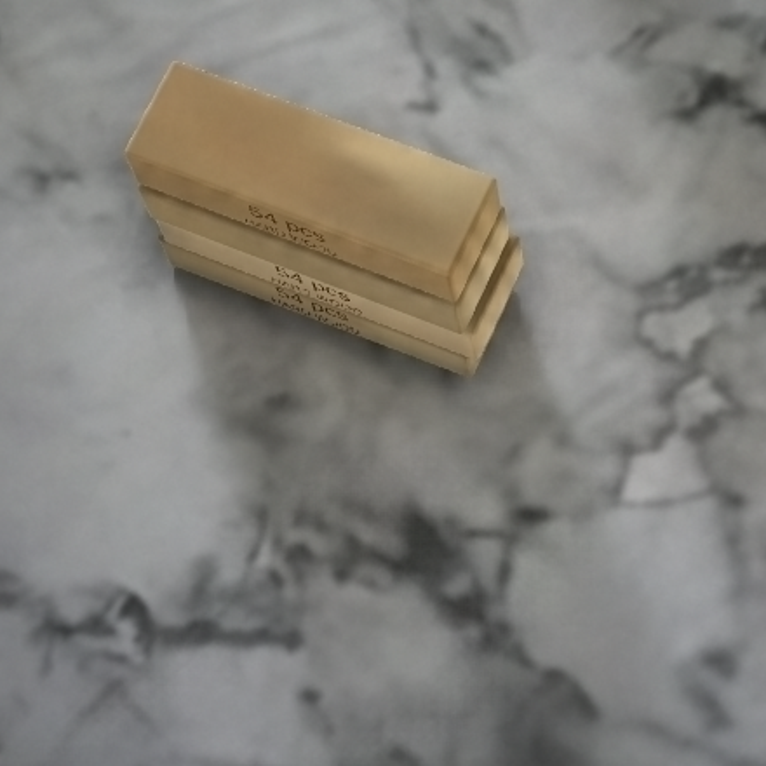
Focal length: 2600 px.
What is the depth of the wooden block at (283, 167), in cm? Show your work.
Actual size ≈ 7.5 cm
Edges: (144, 114), (483, 243)
Size in pixels = √((483 − 144)² + (243 − 114)²) = 363 px
Distance = focal length × actual size ÷ size in pixels = 2600 × 7.5 ÷ 363 = 53.7 cm
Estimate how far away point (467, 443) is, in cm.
56.3
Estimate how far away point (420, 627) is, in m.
0.549
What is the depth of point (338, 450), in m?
0.565
